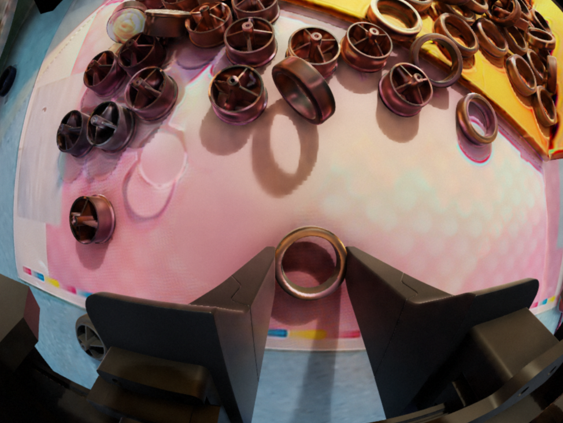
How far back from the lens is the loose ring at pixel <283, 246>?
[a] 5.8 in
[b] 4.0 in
b
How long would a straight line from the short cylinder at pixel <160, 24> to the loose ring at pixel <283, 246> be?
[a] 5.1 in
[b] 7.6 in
a
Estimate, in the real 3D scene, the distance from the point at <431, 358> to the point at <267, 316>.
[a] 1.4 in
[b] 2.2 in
b
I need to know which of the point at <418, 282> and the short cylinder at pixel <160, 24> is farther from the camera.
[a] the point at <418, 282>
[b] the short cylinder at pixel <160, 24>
b
